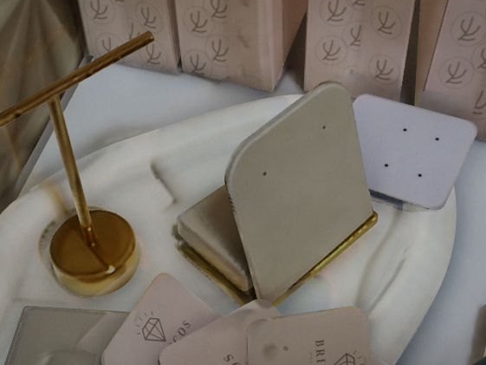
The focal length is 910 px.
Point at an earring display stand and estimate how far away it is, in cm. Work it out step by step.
Pixel: (288, 209)
Endpoints: (203, 271), (359, 140)
Size in the image = sqrt((359 - 203)^2 + (271 - 140)^2) = 204 px
True size: about 7.8 cm
Depth = focal length * true size / size in the image = 910 * 7.8 / 204 = 34.8 cm
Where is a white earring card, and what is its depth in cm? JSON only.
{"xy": [399, 161], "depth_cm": 37.7}
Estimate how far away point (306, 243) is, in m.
0.338
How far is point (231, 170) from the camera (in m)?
0.298
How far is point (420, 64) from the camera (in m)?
0.420
